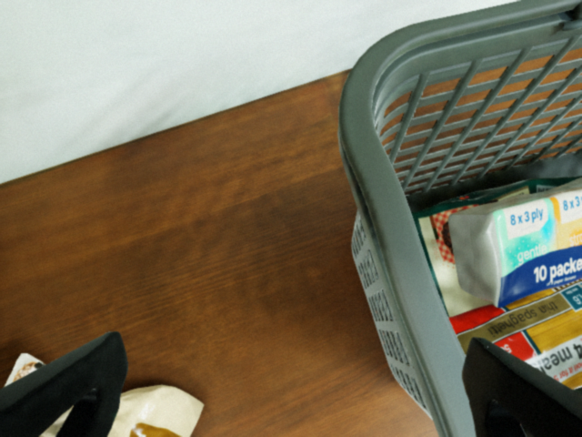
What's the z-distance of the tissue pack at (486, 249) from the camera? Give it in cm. 25.9 centimeters
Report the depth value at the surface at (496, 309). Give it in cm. 29.6 centimeters
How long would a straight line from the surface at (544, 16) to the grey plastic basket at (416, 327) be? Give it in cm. 21.5 centimeters
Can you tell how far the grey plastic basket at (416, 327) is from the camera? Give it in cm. 15.6 centimeters
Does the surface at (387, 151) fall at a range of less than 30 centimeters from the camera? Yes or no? No
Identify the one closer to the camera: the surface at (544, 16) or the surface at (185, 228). The surface at (544, 16)
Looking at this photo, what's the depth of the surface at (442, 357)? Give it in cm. 15.3 centimeters
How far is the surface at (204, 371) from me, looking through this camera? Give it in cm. 40.8 centimeters
